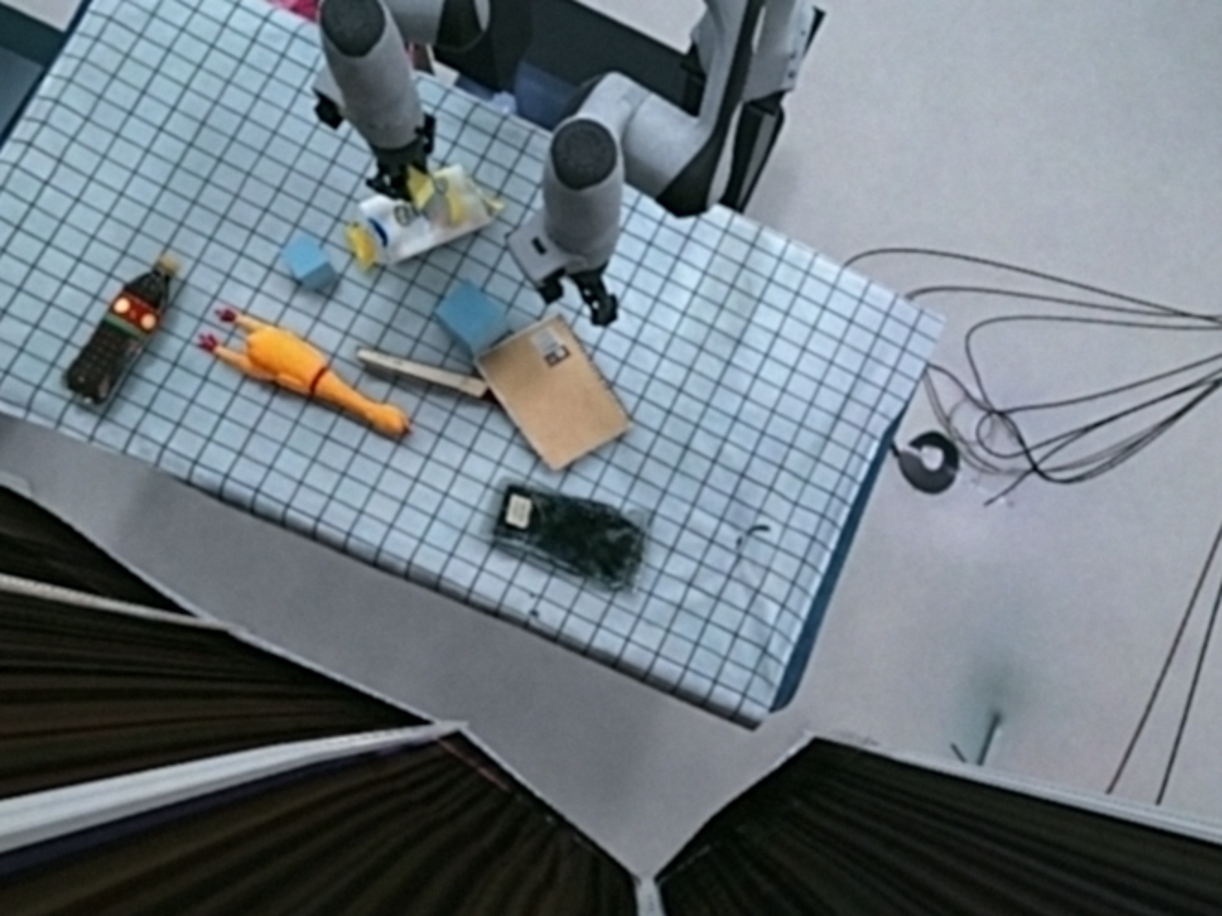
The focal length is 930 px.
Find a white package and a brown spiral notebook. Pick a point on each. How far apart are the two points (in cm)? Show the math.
White package: at (397, 234), depth ≈ 135.2 cm
Brown spiral notebook: at (553, 375), depth ≈ 139.6 cm
Difference in the image plane ≈ 29.4 cm
Depth difference = 139.6 − 135.2 = 4.4 cm
Total distance = √(difference in the image plane² + depth difference²) = √(29.4² + 4.4²) = 29.7 cm
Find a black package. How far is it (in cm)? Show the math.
Position in the image: (594, 555)
Edges: (485, 516), (646, 553)
Apparent size = √((646 − 485)² + (553 − 516)²) = 165 px
True size ≈ 24.1 cm
Distance = focal length × true size ÷ apparent size = 930 × 24.1 ÷ 165 = 135.8 cm
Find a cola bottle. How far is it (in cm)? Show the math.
Position in the image: (152, 292)
Edges: (79, 396), (165, 267)
Apparent size = √((165 − 79)² + (396 − 267)²) = 155 px
True size ≈ 21.5 cm
Distance = focal length × true size ÷ apparent size = 930 × 21.5 ÷ 155 = 129.0 cm
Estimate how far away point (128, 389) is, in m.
1.326
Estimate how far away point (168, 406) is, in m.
1.331
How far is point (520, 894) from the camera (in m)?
1.064
